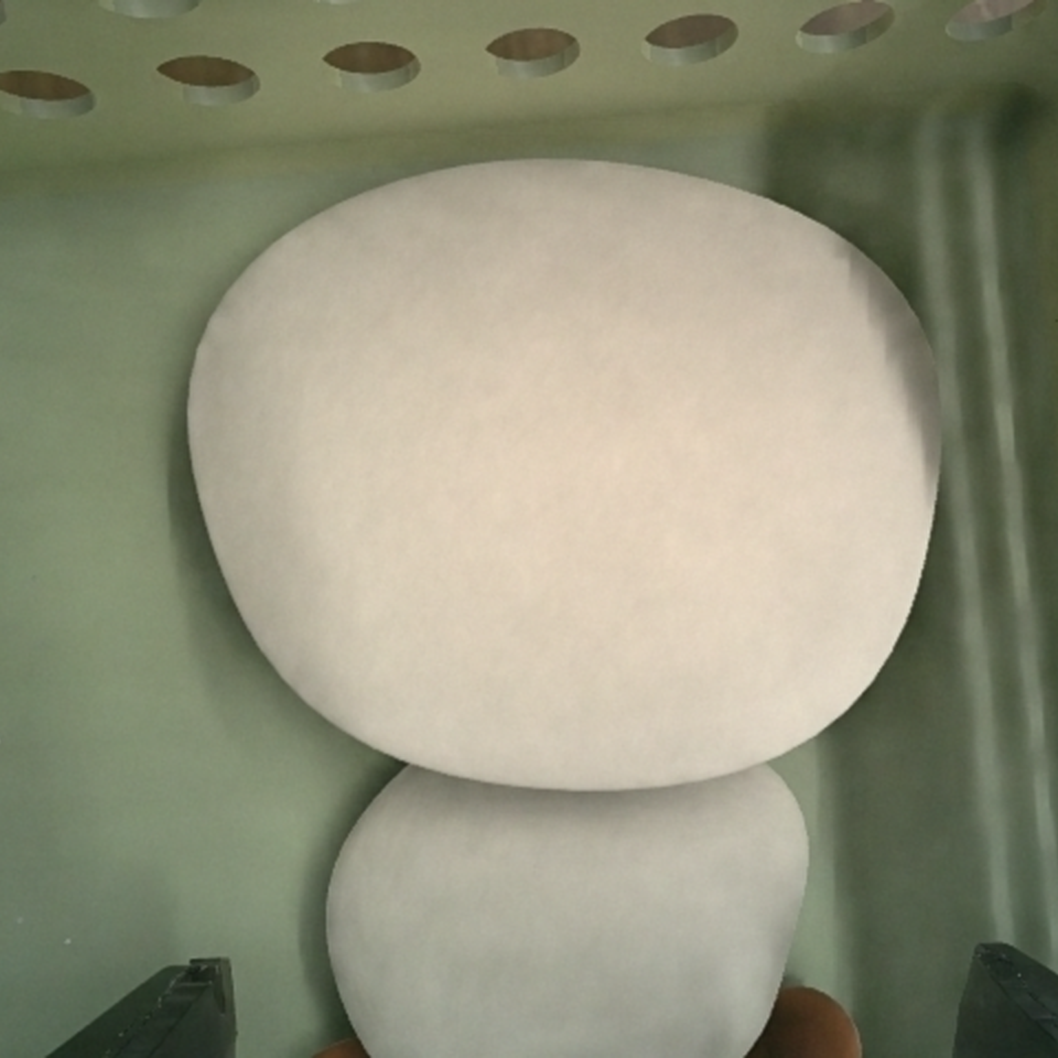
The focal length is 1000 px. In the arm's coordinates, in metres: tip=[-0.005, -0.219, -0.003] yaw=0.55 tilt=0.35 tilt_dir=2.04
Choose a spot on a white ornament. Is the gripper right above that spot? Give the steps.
White ornament: pixel (624, 474)
Going straight down, the gripper lands at: (587, 960)
Offset right in the picture ≈ 0.004 m
Offset up in the picture ≈ 0.047 m
Picture right, in the arm's axes = (cos(yaw), sin(yaw)) = (cos(0.55), sin(0.55)) = (0.853, 0.523)
Picture up, in the arm's axes = (-sin(yaw), cos(yaw)) = (-0.523, 0.853)
Move = offset right × picture right + offset up × picture up = 0.004 × (0.853, 0.523) + 0.047 × (-0.523, 0.853) = (-0.021, 0.042) m
Goal = tip + move = (-0.005, -0.219) + (-0.021, 0.042) = (-0.026, -0.177) m
Distance to move = √((-0.021)² + 0.042²) = 0.047 m
Lined up (within 0.02 m)? 0.047 ≥ 0.02, so no
